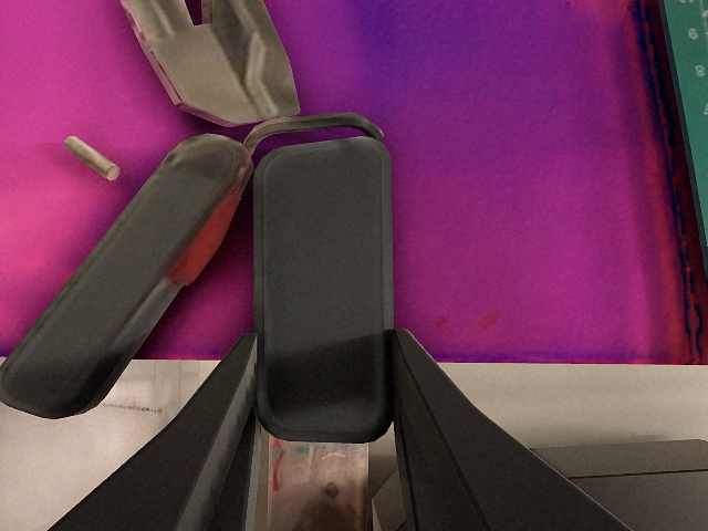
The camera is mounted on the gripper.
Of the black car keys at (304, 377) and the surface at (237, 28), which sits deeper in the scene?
the surface at (237, 28)

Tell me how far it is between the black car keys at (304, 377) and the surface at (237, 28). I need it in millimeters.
approximately 85 mm

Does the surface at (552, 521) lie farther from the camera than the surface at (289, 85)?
no

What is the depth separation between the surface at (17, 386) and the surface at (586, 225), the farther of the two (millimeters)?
approximately 25 mm

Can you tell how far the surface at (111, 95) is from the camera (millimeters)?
approximately 127 mm

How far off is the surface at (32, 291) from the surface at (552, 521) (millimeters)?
approximately 118 mm

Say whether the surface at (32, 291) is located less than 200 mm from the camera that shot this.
yes

